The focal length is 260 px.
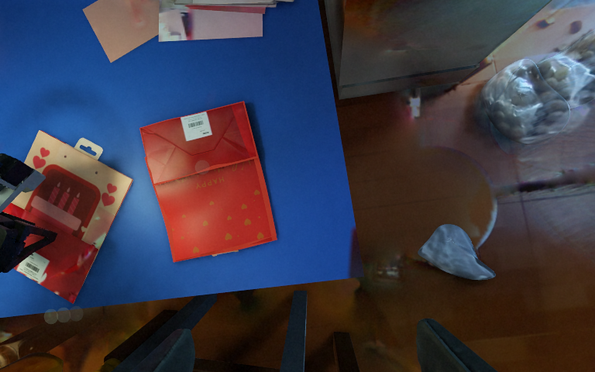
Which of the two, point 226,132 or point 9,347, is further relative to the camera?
point 9,347

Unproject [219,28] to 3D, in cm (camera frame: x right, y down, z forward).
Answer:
(-13.3, -27.0, 45.1)

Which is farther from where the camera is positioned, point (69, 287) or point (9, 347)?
point (9, 347)

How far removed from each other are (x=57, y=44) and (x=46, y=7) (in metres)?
0.071

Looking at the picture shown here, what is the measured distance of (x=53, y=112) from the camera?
46.5 centimetres

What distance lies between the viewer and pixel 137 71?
0.459 meters

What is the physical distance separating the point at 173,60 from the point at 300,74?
0.724 ft

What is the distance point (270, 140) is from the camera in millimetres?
444

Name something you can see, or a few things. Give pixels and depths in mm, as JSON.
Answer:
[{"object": "red gift bag", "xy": [184, 197], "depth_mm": 440}, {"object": "pale blue-grey rag", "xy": [445, 251], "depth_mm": 842}]

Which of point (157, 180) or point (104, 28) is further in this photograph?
point (104, 28)

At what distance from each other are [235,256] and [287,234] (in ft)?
0.313

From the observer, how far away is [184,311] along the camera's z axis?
0.714 m

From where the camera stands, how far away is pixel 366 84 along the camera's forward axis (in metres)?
0.810

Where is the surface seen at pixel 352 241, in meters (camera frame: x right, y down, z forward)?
(0.090, 0.091, 0.433)

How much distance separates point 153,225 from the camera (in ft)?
1.479

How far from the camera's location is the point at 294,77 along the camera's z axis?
0.444 meters

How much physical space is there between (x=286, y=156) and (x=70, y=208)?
0.384 m

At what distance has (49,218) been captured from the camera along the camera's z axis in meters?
0.458
